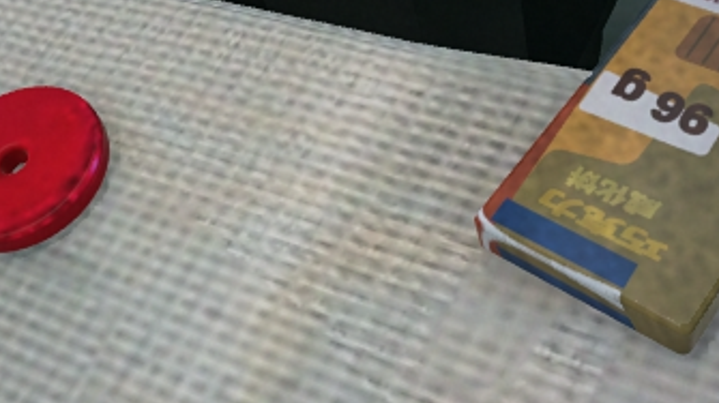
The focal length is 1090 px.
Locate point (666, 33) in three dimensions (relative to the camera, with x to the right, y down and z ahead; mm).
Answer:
(130, -72, 473)

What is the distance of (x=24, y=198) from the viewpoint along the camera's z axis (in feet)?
1.664

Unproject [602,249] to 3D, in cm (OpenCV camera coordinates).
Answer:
(9.2, 1.8, 42.4)

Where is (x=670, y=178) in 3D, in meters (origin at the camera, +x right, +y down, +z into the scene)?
(0.121, -0.009, 0.435)

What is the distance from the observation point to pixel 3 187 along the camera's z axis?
51.4 centimetres

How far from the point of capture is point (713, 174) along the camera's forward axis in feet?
1.417

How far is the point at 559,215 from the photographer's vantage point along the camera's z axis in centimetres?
43.6

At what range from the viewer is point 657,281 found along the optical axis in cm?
41.3

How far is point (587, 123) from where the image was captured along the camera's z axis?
1.499 ft

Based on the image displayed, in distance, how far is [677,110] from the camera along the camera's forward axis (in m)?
0.451

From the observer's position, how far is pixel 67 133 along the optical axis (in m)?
0.524

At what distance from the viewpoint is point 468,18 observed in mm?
834
